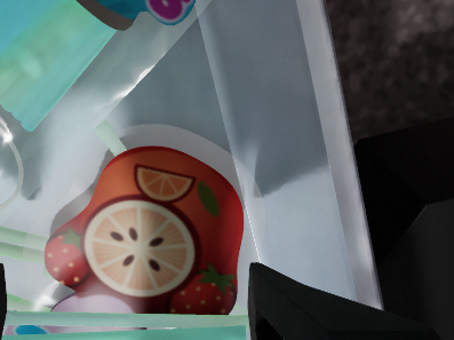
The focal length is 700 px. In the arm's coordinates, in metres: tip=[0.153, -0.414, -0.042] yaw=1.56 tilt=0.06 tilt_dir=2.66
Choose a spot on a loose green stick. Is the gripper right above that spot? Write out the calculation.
Loose green stick: pixel (9, 234)
Spot straight below the gripper: (128, 247)
Error right in the image: about -0.036 m
Error up in the image: about 0.003 m
Image right, in the arm's axes = (cos(yaw), sin(yaw)) = (cos(1.56), sin(1.56)) = (0.011, 1.000)
Image up, in the arm's axes = (-sin(yaw), cos(yaw)) = (-1.000, 0.011)
Move = error right * image right + error up * image up = -0.036 * (0.011, 1.000) + 0.003 * (-1.000, 0.011) = (-0.003, -0.036) m
Goal = tip + move = (0.153, -0.414) + (-0.003, -0.036) = (0.150, -0.450) m
Distance to move = sqrt((-0.003)^2 + (-0.036)^2) = 0.036 m
Lined up (within 0.02 m)? 0.036 >= 0.02, so no
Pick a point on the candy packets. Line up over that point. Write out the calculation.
Candy packets: pixel (162, 214)
Spot straight below the gripper: (128, 247)
Error right in the image: about 0.011 m
Error up in the image: about 0.010 m
Image right, in the arm's axes = (cos(yaw), sin(yaw)) = (cos(1.56), sin(1.56)) = (0.011, 1.000)
Image up, in the arm's axes = (-sin(yaw), cos(yaw)) = (-1.000, 0.011)
Move = error right * image right + error up * image up = 0.011 * (0.011, 1.000) + 0.010 * (-1.000, 0.011) = (-0.010, 0.011) m
Goal = tip + move = (0.153, -0.414) + (-0.010, 0.011) = (0.143, -0.403) m
Distance to move = sqrt((-0.010)^2 + 0.011^2) = 0.015 m
Lined up before the move (within 0.02 m)? 0.015 < 0.02, so yes
